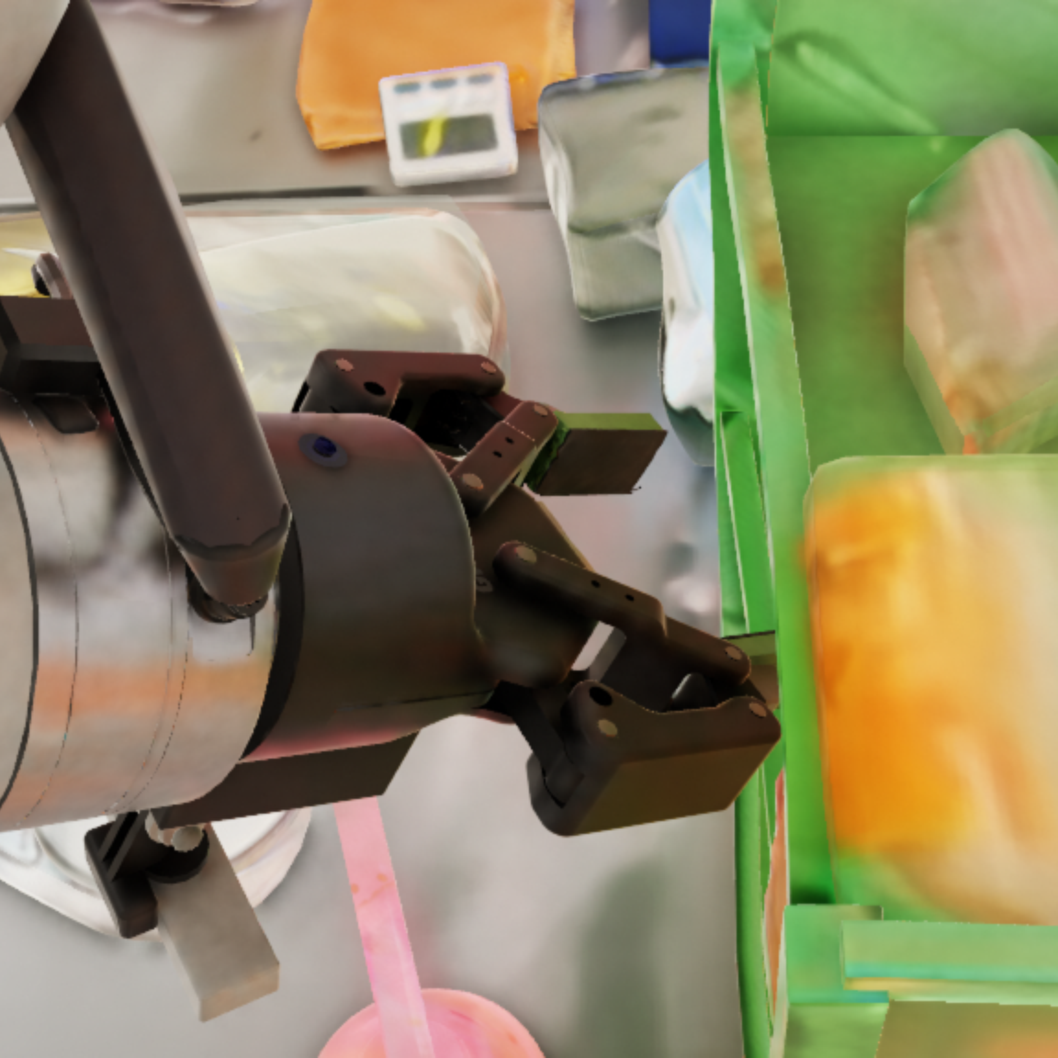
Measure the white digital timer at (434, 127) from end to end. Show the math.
True span ≈ 7.0 cm
Edges: (384, 133), (512, 118)
Apparent span = √((512 - 384)² + (133 - 118)²) = 129 px
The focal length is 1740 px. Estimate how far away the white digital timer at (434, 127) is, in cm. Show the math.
Distance from the camera = focal length × true span / apparent span = 1740 × 7.0 / 129 = 94.4 cm
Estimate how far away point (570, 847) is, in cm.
71.0
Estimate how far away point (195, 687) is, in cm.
32.0
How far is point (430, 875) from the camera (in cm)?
70.3
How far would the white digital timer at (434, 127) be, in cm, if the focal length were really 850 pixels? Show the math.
Distance from the camera = focal length × true span / apparent span = 850 × 7.0 / 129 = 46.1 cm
